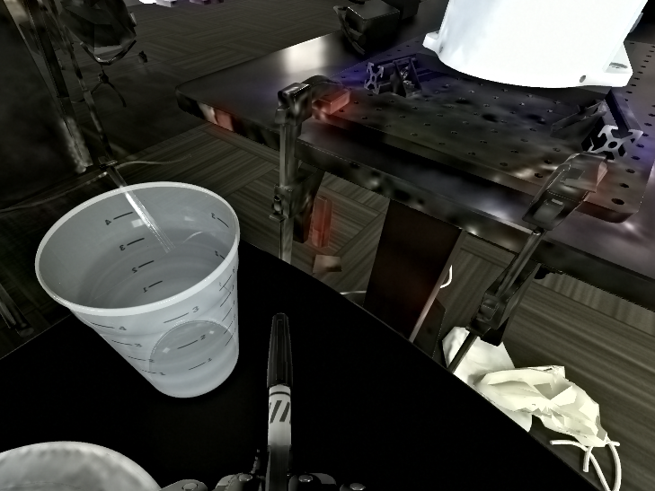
(1) camera to the clear plastic cup at (187,348) distance pls
Solution: 0.175m
(2) Does the clear plastic cup at (187,348) have a width larger than 0.17m? (yes/no)
Solution: no
